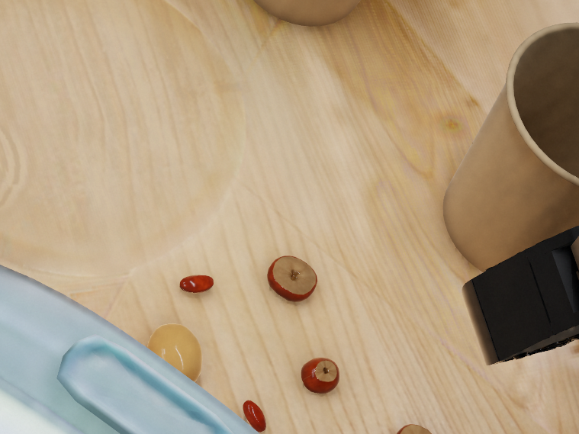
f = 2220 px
For this image, determine the depth of point (313, 278). Measure in cm. Leave out the unit.
Answer:
79.8
For this image, determine the depth of point (521, 266). Measure in cm. Leave out the unit.
Answer:
65.2
For this image, determine the depth of point (53, 378). Measure in cm. Leave out the unit.
Answer:
46.0
For this image, determine the depth of point (571, 132). Measure in cm. Leave out the unit.
Answer:
83.6
